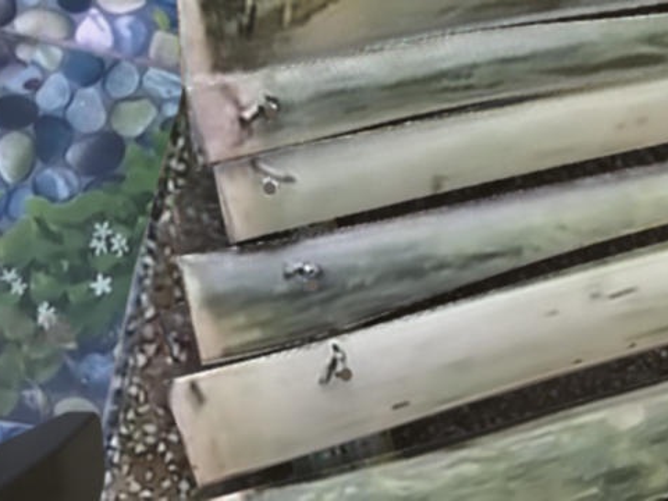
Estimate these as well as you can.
The distance from the camera to the spot at pixel (x=433, y=259) is 10.7 inches.
Between the spot at pixel (x=221, y=77) and the spot at pixel (x=124, y=88), the one lying at greater depth is the spot at pixel (x=124, y=88).
A string stretched from the spot at pixel (x=433, y=259) to the spot at pixel (x=489, y=206) would measure 1.1 inches.
The range from the camera to the spot at pixel (x=633, y=84) is 11.3 inches.
Relative to the camera, the spot at pixel (x=137, y=327) sits at a depth of 11.1 inches.
